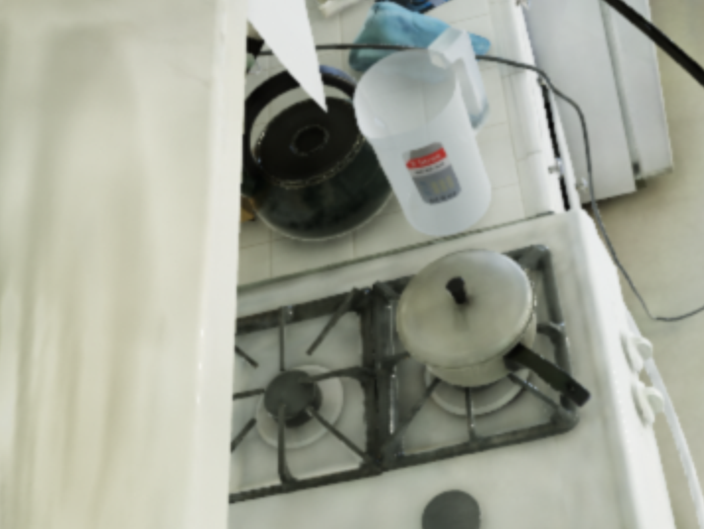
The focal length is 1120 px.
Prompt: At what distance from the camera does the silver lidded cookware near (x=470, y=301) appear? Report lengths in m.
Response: approximately 1.24 m

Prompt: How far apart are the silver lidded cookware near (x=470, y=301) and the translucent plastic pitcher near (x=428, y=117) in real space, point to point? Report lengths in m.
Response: approximately 0.30 m

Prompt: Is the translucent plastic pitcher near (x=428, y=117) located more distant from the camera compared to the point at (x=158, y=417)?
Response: yes

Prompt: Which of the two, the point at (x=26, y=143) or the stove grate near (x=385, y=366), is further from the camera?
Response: the stove grate near (x=385, y=366)

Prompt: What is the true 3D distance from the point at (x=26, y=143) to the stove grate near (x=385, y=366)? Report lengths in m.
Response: approximately 0.71 m

